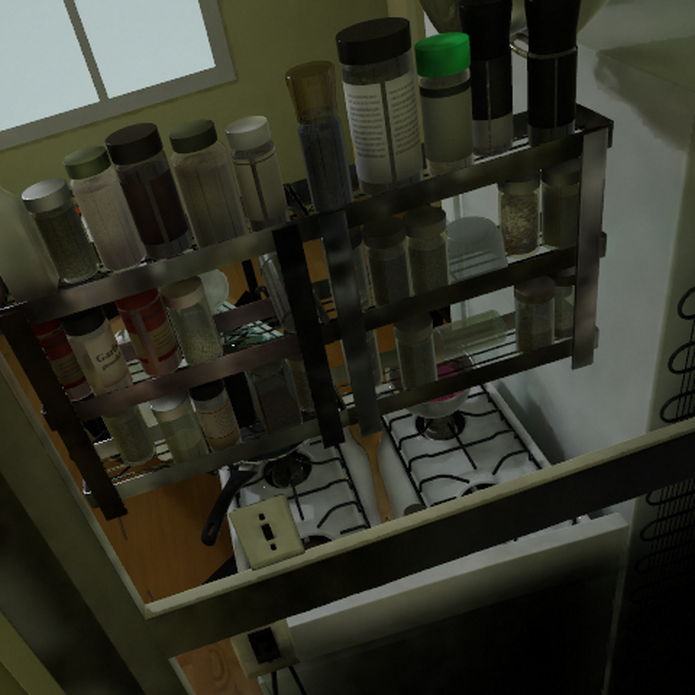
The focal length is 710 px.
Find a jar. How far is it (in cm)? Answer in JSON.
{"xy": [207, 165], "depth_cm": 63.5}
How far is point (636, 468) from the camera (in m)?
0.973
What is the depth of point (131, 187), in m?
0.654
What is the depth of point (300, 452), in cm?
150.9
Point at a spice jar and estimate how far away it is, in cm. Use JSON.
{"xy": [96, 201], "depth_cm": 65.4}
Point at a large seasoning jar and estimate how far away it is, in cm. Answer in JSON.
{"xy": [371, 67], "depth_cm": 62.3}
